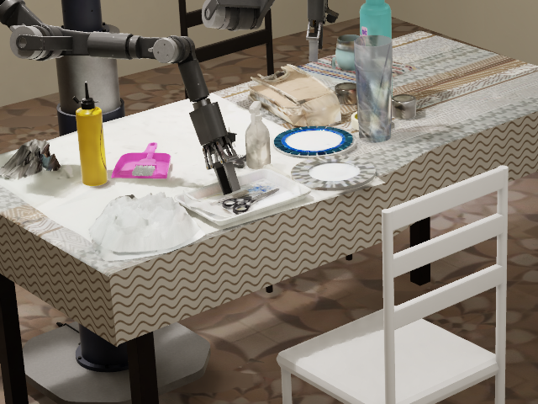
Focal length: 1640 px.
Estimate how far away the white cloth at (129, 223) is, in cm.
367.8
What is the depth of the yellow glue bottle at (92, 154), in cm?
403.5
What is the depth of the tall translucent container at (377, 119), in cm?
403.1
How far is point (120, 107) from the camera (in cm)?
430.6
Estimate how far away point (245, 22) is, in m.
4.185
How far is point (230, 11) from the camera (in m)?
4.153
